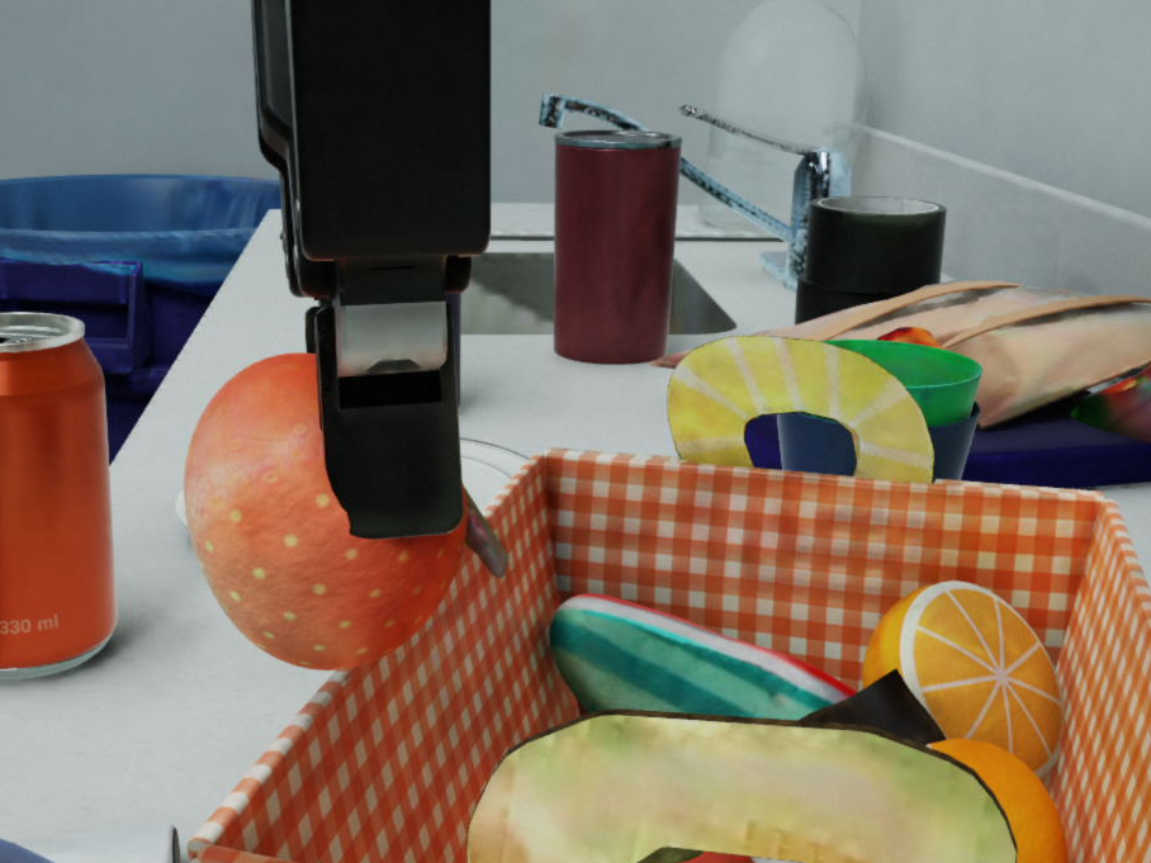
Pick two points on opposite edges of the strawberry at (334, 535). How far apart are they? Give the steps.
Physical size ~ 5.3 cm
Opposite edges: (229, 380), (406, 640)
Size in the image = sqrt((406 - 229)**2 + (640 - 380)**2) = 315 px
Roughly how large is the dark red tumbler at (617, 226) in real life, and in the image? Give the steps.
Physical size ~ 15.7 cm
Opposite edges: (617, 130), (617, 364)
Size in the image = 364 - 130 = 234 px
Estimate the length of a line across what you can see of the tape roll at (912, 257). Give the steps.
Physical size ~ 8.9 cm
Opposite edges: (806, 240), (942, 249)
Size in the image = sqrt((942 - 806)**2 + (249 - 240)**2) = 136 px
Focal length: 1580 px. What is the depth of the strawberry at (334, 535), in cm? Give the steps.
Depth = focal length * physical size / size in the image = 1580 * 5.3 / 315 = 26.6 cm
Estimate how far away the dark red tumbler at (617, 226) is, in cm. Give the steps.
Depth = focal length * physical size / size in the image = 1580 * 15.7 / 234 = 106.0 cm
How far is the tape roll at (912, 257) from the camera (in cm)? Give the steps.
Depth = focal length * physical size / size in the image = 1580 * 8.9 / 136 = 103.4 cm
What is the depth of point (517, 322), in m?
1.485
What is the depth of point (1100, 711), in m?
0.400
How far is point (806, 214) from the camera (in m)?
1.277
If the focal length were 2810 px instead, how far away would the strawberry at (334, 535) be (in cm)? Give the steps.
Depth = focal length * physical size / size in the image = 2810 * 5.3 / 315 = 47.3 cm
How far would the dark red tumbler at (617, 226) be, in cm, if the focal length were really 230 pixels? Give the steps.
Depth = focal length * physical size / size in the image = 230 * 15.7 / 234 = 15.4 cm
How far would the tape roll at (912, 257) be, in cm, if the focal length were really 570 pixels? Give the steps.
Depth = focal length * physical size / size in the image = 570 * 8.9 / 136 = 37.3 cm
